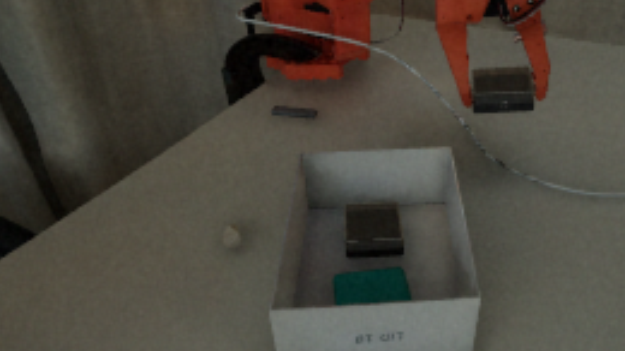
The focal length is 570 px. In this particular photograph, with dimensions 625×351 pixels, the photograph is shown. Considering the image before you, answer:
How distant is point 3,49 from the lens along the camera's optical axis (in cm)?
105.7

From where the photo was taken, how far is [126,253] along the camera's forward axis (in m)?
0.43

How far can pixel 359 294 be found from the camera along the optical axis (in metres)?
0.35

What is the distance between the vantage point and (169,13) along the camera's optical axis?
1178 mm

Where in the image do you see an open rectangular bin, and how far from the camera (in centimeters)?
(436, 224), 42.2 centimeters

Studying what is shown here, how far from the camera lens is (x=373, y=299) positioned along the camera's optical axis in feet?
1.12

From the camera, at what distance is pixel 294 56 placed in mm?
621

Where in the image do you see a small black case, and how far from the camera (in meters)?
(373, 219), 0.407 meters

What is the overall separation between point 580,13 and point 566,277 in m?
0.47

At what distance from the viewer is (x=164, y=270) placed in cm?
41.3

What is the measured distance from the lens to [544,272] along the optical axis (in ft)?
1.21

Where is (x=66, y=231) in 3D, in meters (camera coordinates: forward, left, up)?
(0.462, 0.182, -0.048)

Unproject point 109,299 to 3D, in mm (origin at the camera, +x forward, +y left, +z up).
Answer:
(393, 132, -86)
